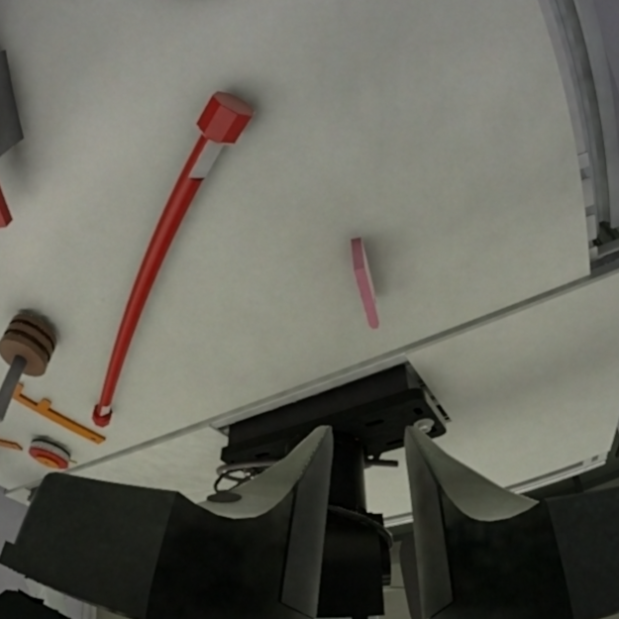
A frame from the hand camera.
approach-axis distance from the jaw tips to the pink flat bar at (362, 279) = 8.6 cm
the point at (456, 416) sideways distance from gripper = right: 8.9 cm
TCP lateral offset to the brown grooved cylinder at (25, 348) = left: 24.2 cm
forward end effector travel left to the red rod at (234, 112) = 8.1 cm
